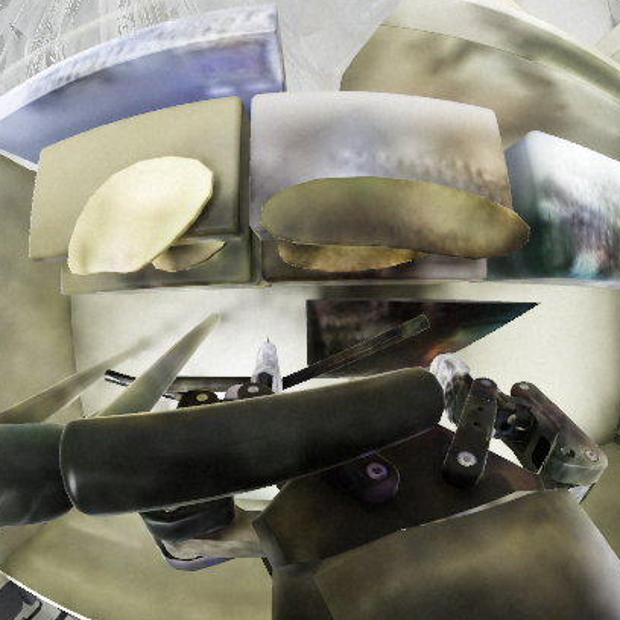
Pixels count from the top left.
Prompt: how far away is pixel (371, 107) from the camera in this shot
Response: 12.2cm.

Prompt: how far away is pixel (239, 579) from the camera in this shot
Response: 15.7cm.

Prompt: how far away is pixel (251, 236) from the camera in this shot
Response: 15.6cm.

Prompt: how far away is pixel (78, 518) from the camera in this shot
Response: 18.5cm.

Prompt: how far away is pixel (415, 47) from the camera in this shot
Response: 11.6cm.

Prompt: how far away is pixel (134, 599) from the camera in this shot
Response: 12.0cm.

